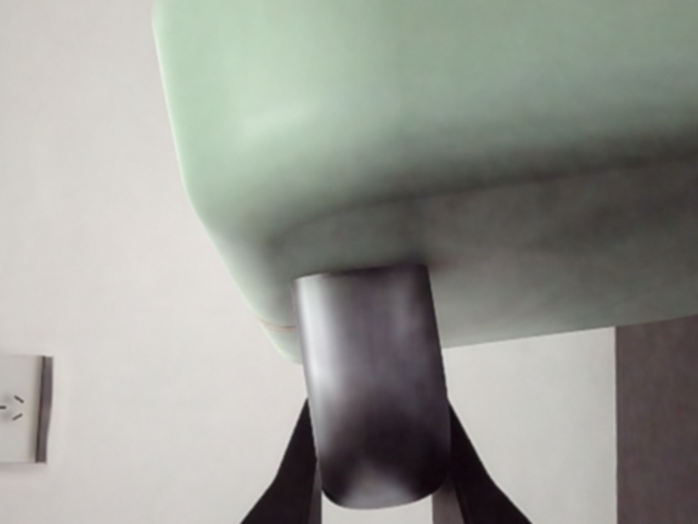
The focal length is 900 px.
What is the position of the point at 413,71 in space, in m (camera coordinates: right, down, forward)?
(0.007, -0.020, 0.093)

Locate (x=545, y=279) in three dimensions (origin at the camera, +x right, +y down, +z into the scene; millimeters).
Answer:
(38, 4, 176)

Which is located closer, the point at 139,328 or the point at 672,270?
the point at 672,270

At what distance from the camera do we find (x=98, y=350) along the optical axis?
0.709 meters

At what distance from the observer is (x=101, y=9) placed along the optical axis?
30.33 inches

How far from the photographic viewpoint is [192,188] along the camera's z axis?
110 mm

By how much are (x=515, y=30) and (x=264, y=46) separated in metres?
0.026

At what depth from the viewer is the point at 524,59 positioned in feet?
0.307

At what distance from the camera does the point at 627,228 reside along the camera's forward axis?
0.443 ft

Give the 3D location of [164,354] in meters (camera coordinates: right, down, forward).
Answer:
(-0.147, 0.074, 0.709)

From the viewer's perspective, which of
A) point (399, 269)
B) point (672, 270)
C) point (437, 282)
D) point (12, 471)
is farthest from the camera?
point (12, 471)

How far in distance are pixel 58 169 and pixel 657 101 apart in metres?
0.702

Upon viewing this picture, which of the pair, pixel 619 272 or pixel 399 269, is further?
pixel 619 272

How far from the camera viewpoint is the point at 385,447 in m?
0.140

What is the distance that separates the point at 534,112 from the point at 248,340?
633mm

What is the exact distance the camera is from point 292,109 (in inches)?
3.74

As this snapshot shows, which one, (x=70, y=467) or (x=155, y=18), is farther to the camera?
(x=70, y=467)

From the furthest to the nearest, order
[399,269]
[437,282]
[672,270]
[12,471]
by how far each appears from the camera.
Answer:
[12,471], [672,270], [437,282], [399,269]

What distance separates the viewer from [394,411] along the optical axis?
138mm

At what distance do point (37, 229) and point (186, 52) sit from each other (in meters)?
0.666

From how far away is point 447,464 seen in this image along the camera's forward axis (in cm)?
14.9
